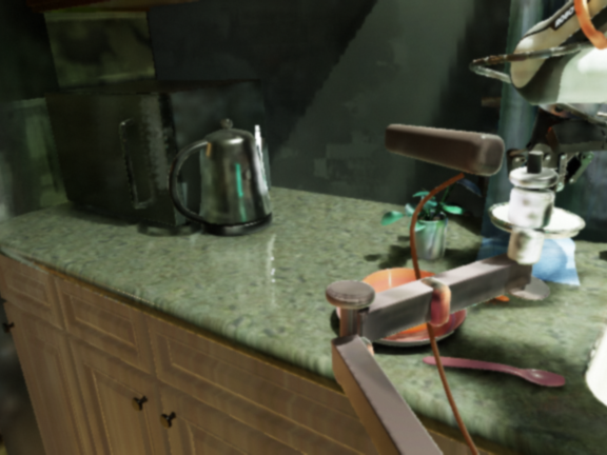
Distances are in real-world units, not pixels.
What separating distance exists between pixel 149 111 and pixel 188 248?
1.020 ft

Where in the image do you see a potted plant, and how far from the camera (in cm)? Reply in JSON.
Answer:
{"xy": [434, 239], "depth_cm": 96.3}

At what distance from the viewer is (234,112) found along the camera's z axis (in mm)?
1299

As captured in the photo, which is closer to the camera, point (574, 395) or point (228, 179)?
point (574, 395)

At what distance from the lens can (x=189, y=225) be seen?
125.7 centimetres

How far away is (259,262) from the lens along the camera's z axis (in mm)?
1024

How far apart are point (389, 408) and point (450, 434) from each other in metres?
0.318

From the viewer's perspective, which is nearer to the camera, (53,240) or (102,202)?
(53,240)

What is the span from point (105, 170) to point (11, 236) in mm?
270

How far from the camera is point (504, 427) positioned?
1.865 ft

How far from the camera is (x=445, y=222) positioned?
3.150 feet

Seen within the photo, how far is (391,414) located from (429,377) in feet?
1.175

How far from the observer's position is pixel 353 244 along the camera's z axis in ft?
3.544

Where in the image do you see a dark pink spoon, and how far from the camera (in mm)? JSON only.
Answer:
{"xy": [540, 376], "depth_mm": 636}

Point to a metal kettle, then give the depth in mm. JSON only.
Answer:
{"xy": [246, 197], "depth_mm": 1154}

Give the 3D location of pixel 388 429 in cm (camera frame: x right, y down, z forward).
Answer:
(4.9, 11.7, 30.8)

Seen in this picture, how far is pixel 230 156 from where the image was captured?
3.688 feet

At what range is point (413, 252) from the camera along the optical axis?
0.456 meters

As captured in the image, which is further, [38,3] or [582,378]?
[38,3]

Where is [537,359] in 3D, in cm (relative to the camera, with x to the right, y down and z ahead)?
(29.8, 16.8, 67.6)
